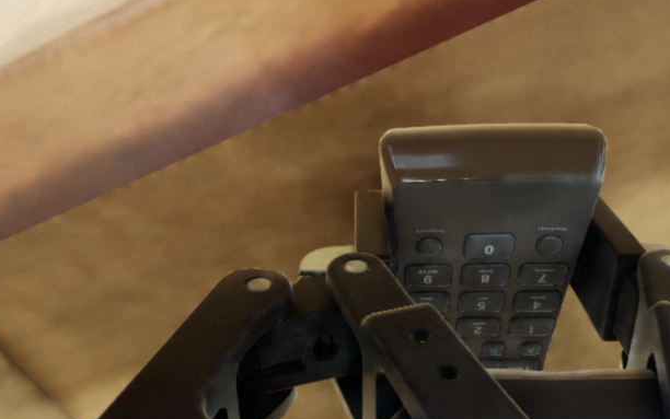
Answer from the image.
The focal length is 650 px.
depth reading for pixel (492,205) (metres): 0.136
distance pixel (65,396) to pixel (646,260) (metres): 0.211
depth reading for pixel (96,300) (metres): 0.222
larger camera distance pixel (440,356) or pixel (646,260): pixel (646,260)
pixel (554,69) z distance from camera (metres): 0.183
camera range to pixel (65,396) (metres): 0.246
